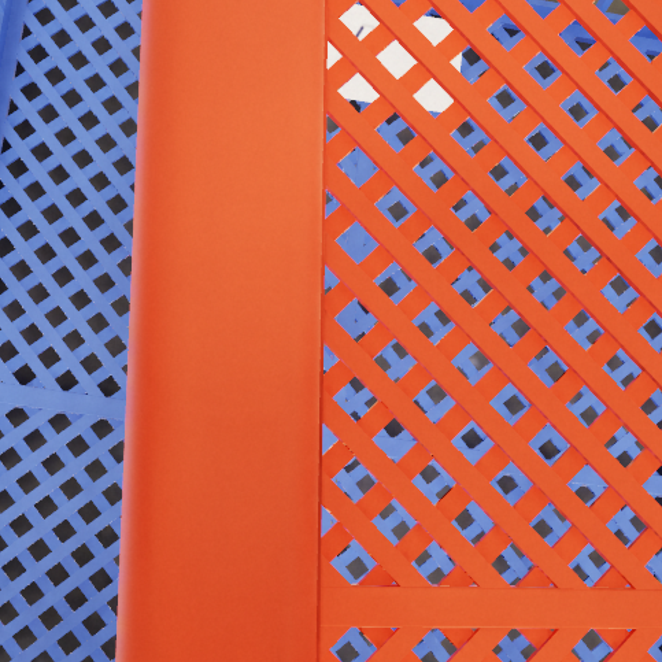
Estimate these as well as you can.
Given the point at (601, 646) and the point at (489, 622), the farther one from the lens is the point at (601, 646).
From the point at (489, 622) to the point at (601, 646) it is 0.187 m.
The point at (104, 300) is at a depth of 0.329 m.
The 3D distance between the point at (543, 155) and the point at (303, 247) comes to 0.294 m.
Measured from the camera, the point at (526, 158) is 0.181 m away.
